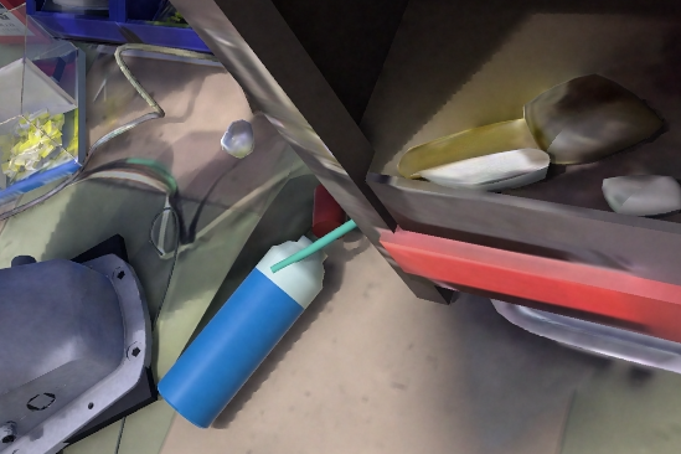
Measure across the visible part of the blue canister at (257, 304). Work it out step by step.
True size ≈ 5.2 cm
Endpoints: (236, 287), (288, 329)
Size in the image = √((288 − 236)² + (329 − 287)²) = 67 px
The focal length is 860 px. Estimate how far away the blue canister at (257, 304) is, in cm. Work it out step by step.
Depth = focal length × true size ÷ size in the image = 860 × 5.2 ÷ 67 = 66.7 cm
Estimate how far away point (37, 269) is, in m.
0.729
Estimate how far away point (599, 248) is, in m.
0.448
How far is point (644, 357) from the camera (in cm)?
53.7
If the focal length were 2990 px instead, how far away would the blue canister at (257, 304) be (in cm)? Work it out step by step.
Depth = focal length × true size ÷ size in the image = 2990 × 5.2 ÷ 67 = 232.1 cm
